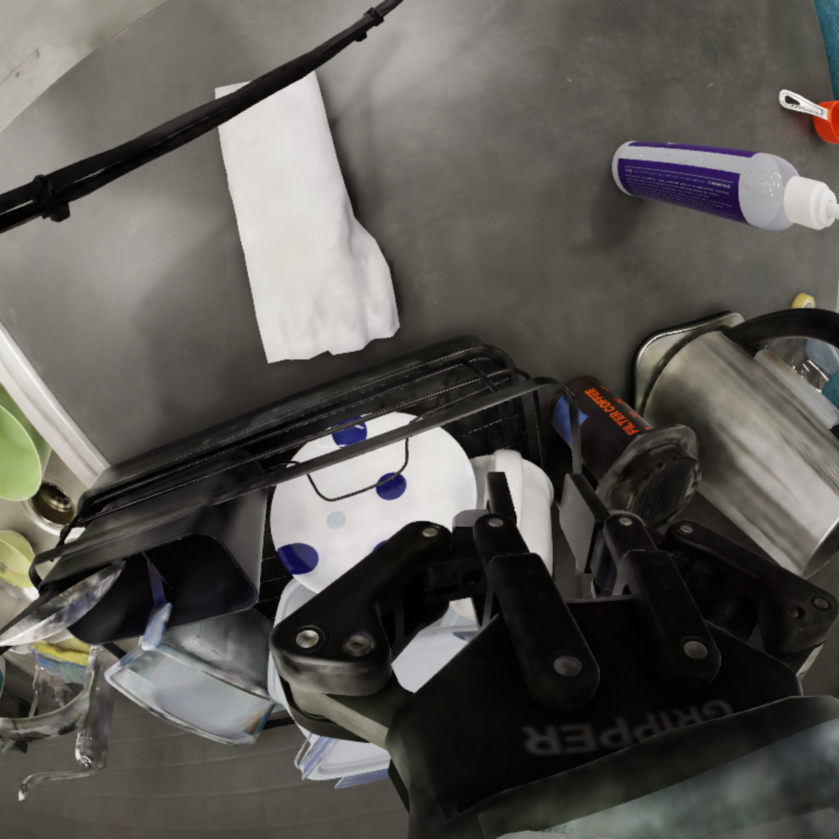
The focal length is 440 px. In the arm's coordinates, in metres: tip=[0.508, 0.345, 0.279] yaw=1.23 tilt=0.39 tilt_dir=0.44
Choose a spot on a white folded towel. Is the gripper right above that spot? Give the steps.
White folded towel: pixel (285, 174)
Going straight down, the gripper lands at: (421, 322)
Offset right in the picture ~ -0.089 m
Offset up in the picture ~ 0.115 m
Picture right, in the arm's axes = (cos(yaw), sin(yaw)) = (cos(1.23), sin(1.23)) = (0.334, 0.942)
Picture up, in the arm's axes = (-sin(yaw), cos(yaw)) = (-0.942, 0.334)
Move = offset right * picture right + offset up * picture up = -0.089 * (0.334, 0.942) + 0.115 * (-0.942, 0.334) = (-0.138, -0.045) m
New position = tip + move = (0.508, 0.345) + (-0.138, -0.045) = (0.370, 0.300) m
Length of the move = sqrt((-0.138)**2 + (-0.045)**2) = 0.145 m
Lined up (within 0.02 m)? 0.145 >= 0.02, so no
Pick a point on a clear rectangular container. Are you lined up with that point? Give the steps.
Clear rectangular container: pixel (219, 698)
Going straight down, the gripper lands at: (421, 322)
Offset right in the picture ~ -0.223 m
Offset up in the picture ~ -0.269 m
Picture right, in the arm's axes = (cos(yaw), sin(yaw)) = (cos(1.23), sin(1.23)) = (0.334, 0.942)
Picture up, in the arm's axes = (-sin(yaw), cos(yaw)) = (-0.942, 0.334)
Move = offset right * picture right + offset up * picture up = -0.223 * (0.334, 0.942) + (-0.269) * (-0.942, 0.334) = (0.179, -0.300) m
New position = tip + move = (0.508, 0.345) + (0.179, -0.300) = (0.687, 0.045) m
Length of the move = sqrt(0.179**2 + (-0.300)**2) = 0.349 m
Lined up (within 0.02 m)? 0.349 >= 0.02, so no
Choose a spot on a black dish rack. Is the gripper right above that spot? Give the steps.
Black dish rack: pixel (480, 417)
Going straight down, the gripper lands at: (421, 322)
Offset right in the picture ~ 0.047 m
Offset up in the picture ~ -0.083 m
Picture right, in the arm's axes = (cos(yaw), sin(yaw)) = (cos(1.23), sin(1.23)) = (0.334, 0.942)
Picture up, in the arm's axes = (-sin(yaw), cos(yaw)) = (-0.942, 0.334)
Move = offset right * picture right + offset up * picture up = 0.047 * (0.334, 0.942) + (-0.083) * (-0.942, 0.334) = (0.094, 0.017) m
New position = tip + move = (0.508, 0.345) + (0.094, 0.017) = (0.602, 0.362) m
Length of the move = sqrt(0.094**2 + 0.017**2) = 0.096 m
Lined up (within 0.02 m)? 0.096 >= 0.02, so no
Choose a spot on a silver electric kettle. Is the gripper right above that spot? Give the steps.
Silver electric kettle: pixel (778, 493)
Going straight down, the gripper lands at: (421, 322)
Offset right in the picture ~ 0.234 m
Offset up in the picture ~ -0.073 m
Picture right, in the arm's axes = (cos(yaw), sin(yaw)) = (cos(1.23), sin(1.23)) = (0.334, 0.942)
Picture up, in the arm's axes = (-sin(yaw), cos(yaw)) = (-0.942, 0.334)
Move = offset right * picture right + offset up * picture up = 0.234 * (0.334, 0.942) + (-0.073) * (-0.942, 0.334) = (0.147, 0.196) m
New position = tip + move = (0.508, 0.345) + (0.147, 0.196) = (0.655, 0.541) m
Length of the move = sqrt(0.147**2 + 0.196**2) = 0.245 m
Lined up (within 0.02 m)? 0.245 >= 0.02, so no
